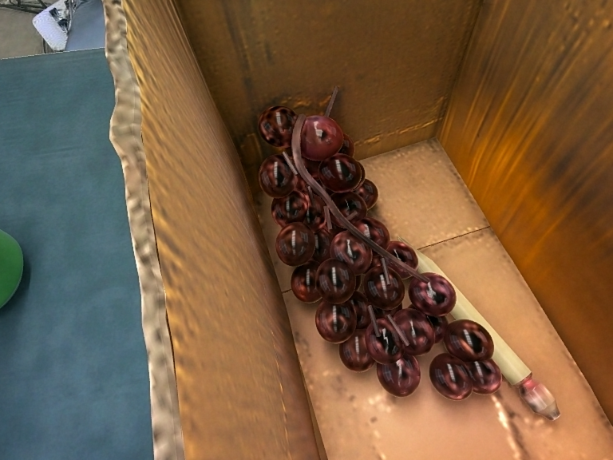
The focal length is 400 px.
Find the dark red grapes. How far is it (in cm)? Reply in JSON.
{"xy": [330, 225], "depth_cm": 17.3}
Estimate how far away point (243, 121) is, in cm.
18.6
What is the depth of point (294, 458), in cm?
9.7
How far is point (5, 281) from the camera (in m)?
0.214
